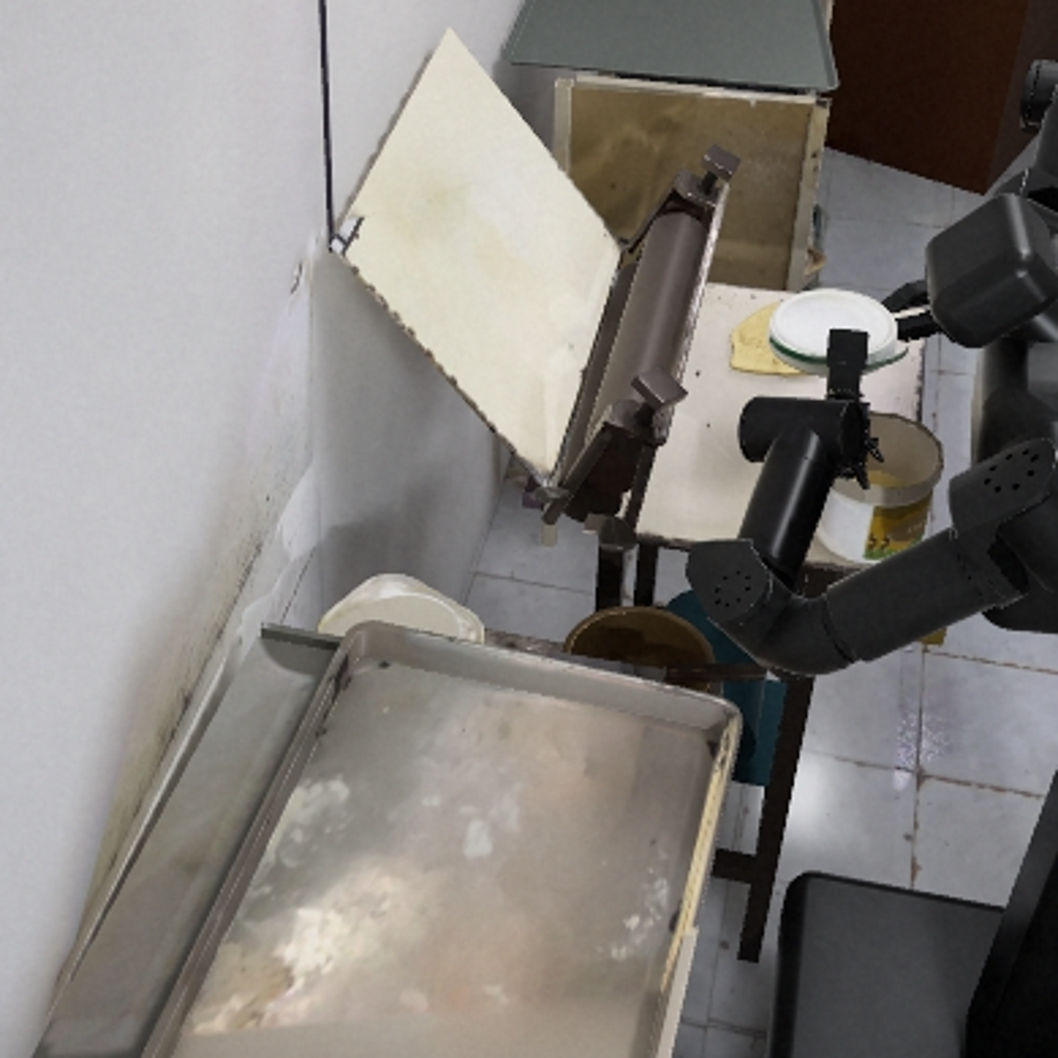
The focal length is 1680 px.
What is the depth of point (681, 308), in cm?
242.7
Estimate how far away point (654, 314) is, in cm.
238.9
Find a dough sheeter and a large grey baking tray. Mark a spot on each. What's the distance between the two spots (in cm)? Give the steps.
Dough sheeter: at (624, 379), depth ≈ 227.9 cm
Large grey baking tray: at (485, 817), depth ≈ 179.6 cm
Offset in the image plane ≈ 54.9 cm
Depth offset = 227.9 - 179.6 = 48.3 cm
Total distance = √(offset in the image plane² + depth offset²) = √(54.9² + 48.3²) = 73.1 cm
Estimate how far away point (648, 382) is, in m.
2.120
